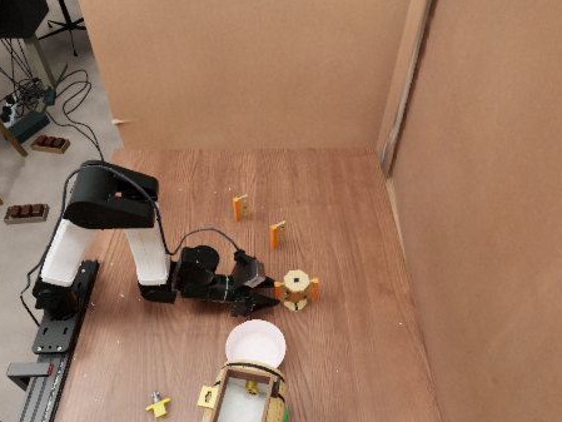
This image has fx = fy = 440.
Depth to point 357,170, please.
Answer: I'd say 129.1 cm.
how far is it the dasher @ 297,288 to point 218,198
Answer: Somewhere around 41.0 cm.
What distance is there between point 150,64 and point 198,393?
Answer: That's roughly 80.3 cm.
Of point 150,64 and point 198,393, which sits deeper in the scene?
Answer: Probably point 150,64.
